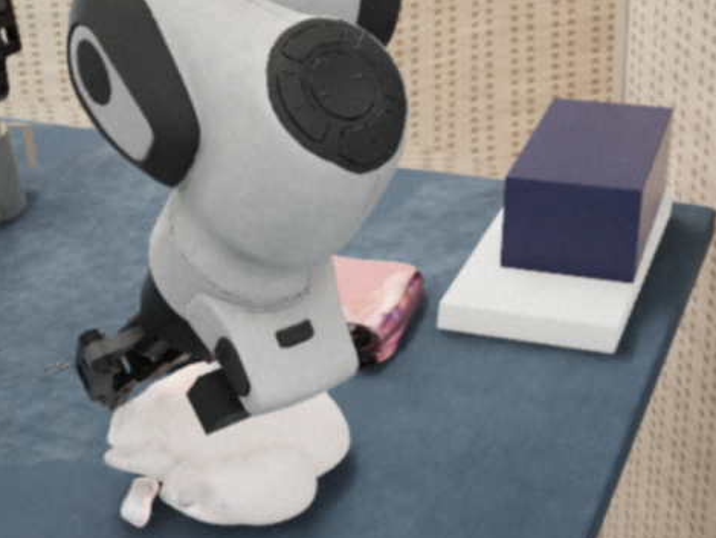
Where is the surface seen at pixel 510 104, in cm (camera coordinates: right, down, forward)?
(21.4, -23.1, 191.2)

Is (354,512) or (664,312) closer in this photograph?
(354,512)

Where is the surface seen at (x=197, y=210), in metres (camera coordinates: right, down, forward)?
(-0.077, -0.028, 0.646)

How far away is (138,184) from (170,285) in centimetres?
63.9

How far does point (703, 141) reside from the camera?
1.257 m

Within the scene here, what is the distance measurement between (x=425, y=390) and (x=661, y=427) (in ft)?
1.853

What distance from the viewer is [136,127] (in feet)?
2.050

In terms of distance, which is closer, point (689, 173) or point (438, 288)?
point (438, 288)

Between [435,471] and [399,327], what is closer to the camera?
[435,471]

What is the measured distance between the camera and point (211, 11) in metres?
0.605

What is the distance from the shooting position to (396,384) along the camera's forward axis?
971mm

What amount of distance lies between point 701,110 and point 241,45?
2.491ft

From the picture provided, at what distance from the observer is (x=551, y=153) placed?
1095mm

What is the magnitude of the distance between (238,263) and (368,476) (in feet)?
0.873

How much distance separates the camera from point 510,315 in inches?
40.01

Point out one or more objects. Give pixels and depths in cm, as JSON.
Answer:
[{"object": "white long box", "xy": [501, 301], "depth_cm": 102.9}]

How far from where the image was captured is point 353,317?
1009mm

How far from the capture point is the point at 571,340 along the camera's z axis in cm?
100.7
